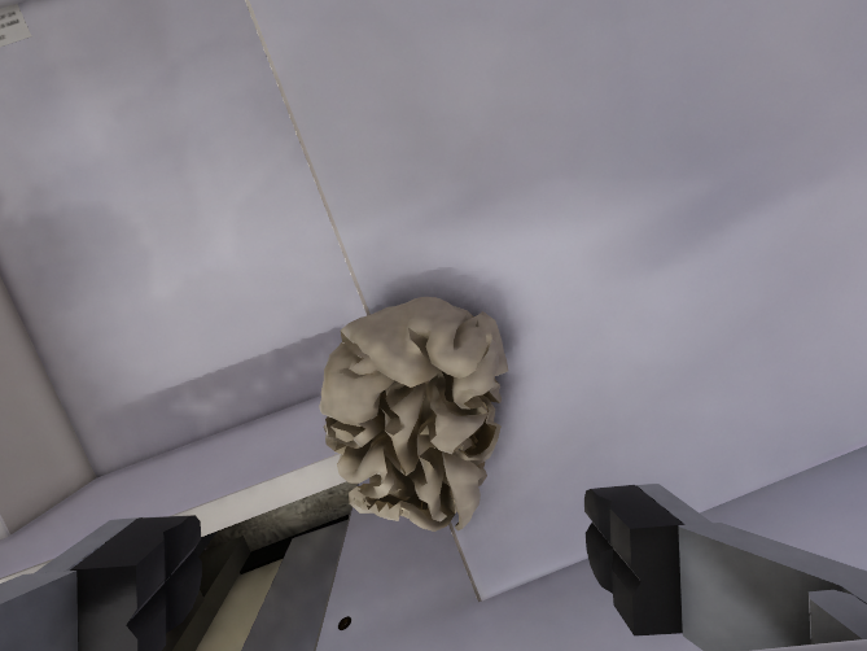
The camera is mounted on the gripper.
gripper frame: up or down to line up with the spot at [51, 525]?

Move down.

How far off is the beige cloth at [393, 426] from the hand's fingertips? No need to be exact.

Around 2 inches, I'd say.

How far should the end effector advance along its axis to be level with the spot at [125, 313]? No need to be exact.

About 10 inches, forward only.

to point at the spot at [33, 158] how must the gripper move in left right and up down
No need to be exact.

That's 12 inches left and 6 inches up.

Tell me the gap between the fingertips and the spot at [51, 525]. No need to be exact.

Estimated at 12 inches.

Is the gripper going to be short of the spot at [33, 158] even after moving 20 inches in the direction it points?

No.

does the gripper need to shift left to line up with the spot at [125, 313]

Yes.

